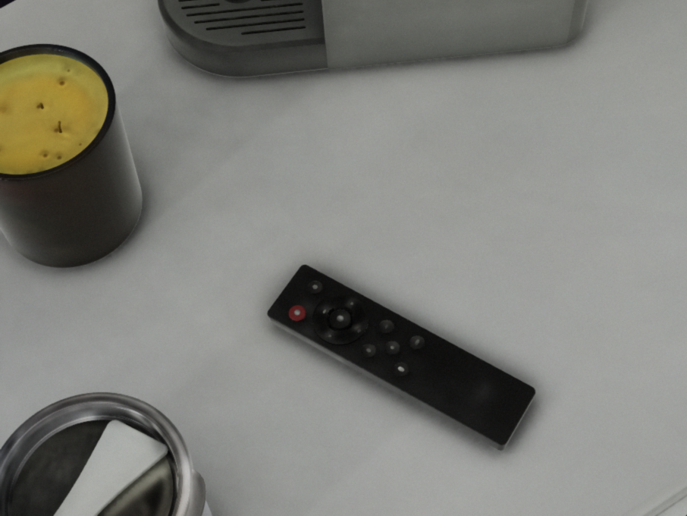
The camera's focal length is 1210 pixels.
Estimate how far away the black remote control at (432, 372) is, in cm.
67.9
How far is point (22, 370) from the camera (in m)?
0.68
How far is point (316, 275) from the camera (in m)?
0.69
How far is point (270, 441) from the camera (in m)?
0.65
